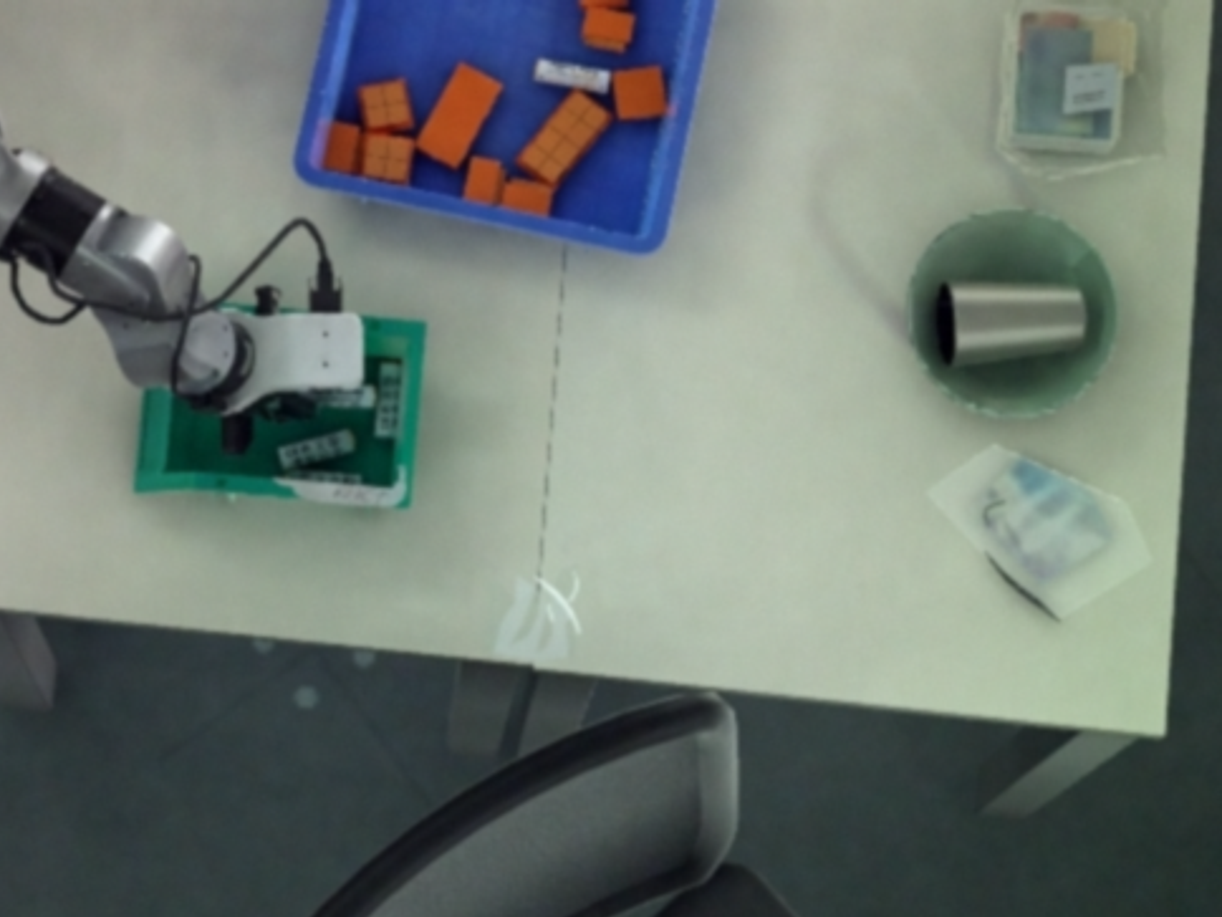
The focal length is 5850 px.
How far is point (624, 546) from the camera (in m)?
3.85
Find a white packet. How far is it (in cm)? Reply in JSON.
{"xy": [1081, 536], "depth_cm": 384.0}
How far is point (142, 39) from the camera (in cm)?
388.9
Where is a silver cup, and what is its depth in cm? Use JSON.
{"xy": [990, 317], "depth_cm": 380.2}
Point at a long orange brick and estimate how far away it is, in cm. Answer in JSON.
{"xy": [435, 142], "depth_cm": 386.4}
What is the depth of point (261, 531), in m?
3.85
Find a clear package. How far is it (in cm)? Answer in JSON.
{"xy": [1051, 97], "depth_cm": 383.3}
